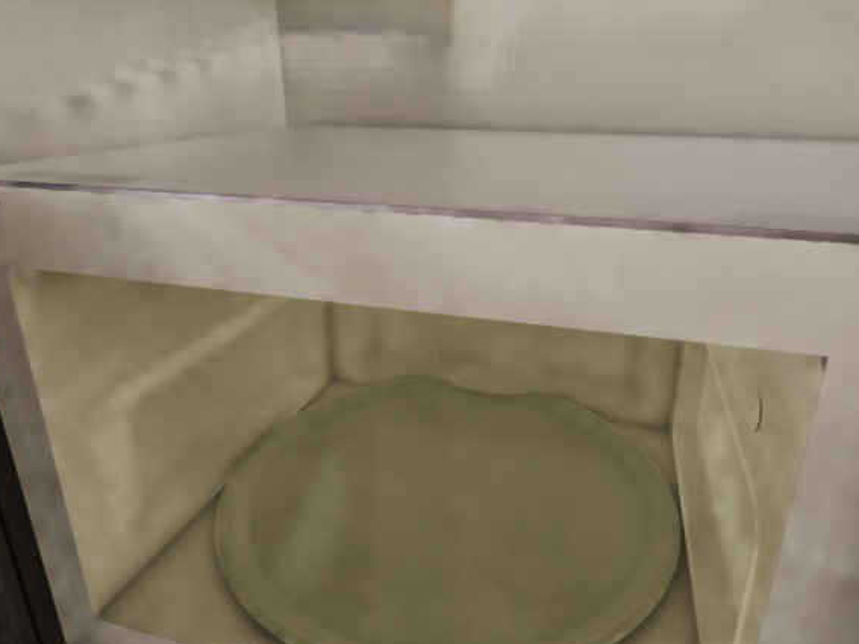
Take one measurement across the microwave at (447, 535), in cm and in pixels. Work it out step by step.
Real size: about 28.1 cm
Edges: (219, 504), (675, 566)
Size in the image = sqrt((675 - 219)^2 + (566 - 504)^2) = 460 px
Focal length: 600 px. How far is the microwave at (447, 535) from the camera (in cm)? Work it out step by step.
Distance from the camera = focal length * real size / size in the image = 600 * 28.1 / 460 = 36.7 cm
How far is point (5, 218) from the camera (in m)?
0.243
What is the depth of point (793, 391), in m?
0.204
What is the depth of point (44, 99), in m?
0.328
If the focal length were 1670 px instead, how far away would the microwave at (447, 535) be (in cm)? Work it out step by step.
Distance from the camera = focal length * real size / size in the image = 1670 * 28.1 / 460 = 102.0 cm
